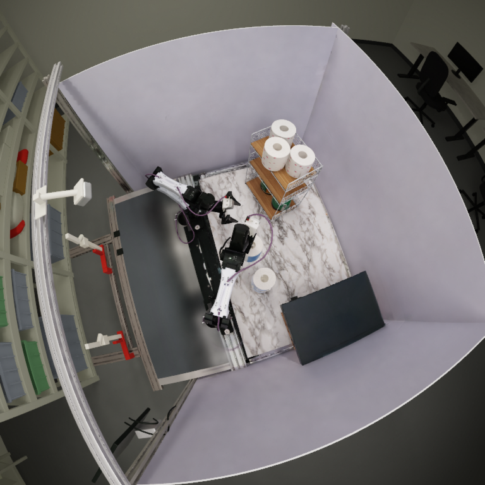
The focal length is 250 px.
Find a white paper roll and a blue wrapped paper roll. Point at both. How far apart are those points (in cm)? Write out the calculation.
White paper roll: at (302, 154), depth ≈ 101.7 cm
Blue wrapped paper roll: at (257, 282), depth ≈ 117.7 cm
Gap across the image ≈ 60.4 cm
Depth gap = 117.7 - 101.7 = 16.0 cm
Distance = sqrt(gap across the image^2 + depth gap^2) = sqrt(60.4^2 + 16.0^2) = 62.5 cm
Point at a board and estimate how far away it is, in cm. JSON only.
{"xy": [318, 338], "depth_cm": 100.1}
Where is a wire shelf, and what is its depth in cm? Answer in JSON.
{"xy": [282, 182], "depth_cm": 107.8}
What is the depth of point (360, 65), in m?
0.732
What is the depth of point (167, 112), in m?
0.999
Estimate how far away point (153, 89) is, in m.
0.850
